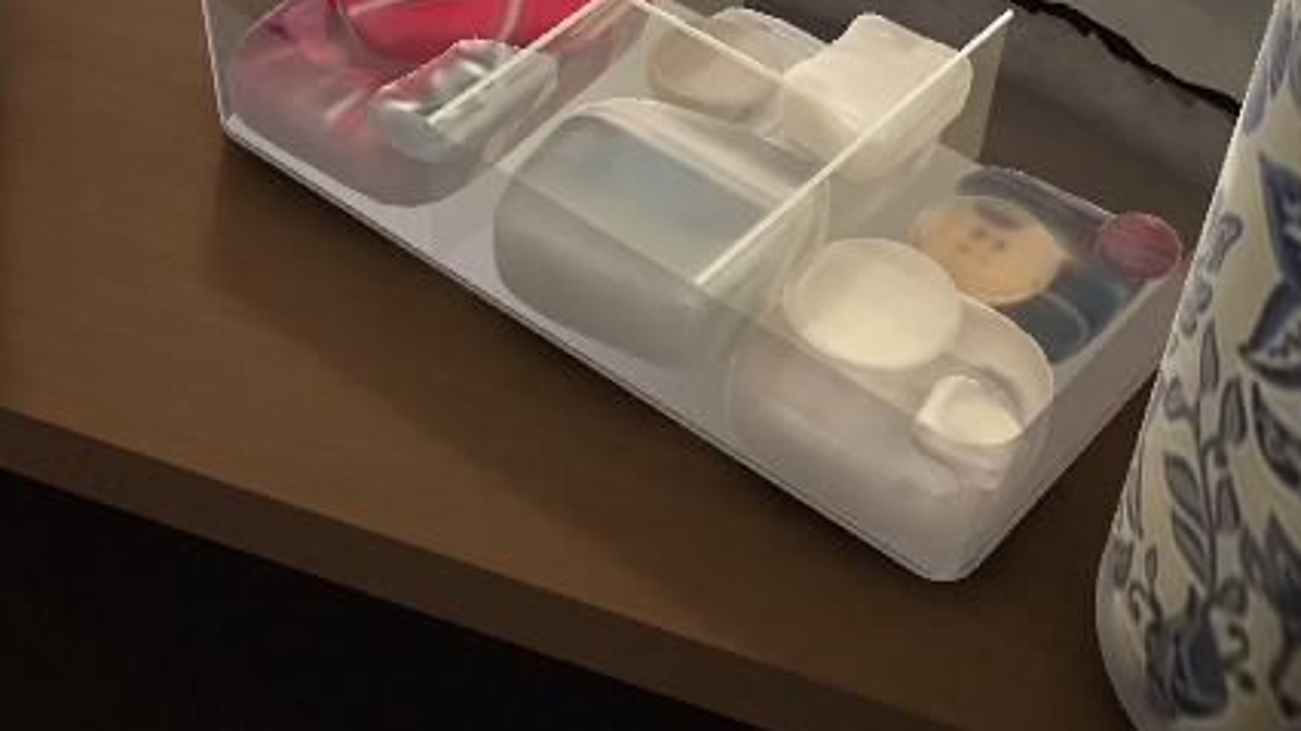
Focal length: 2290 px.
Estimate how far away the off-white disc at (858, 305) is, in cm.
36.2
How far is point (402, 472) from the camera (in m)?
0.357
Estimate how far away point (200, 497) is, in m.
0.359
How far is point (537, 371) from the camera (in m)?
0.374
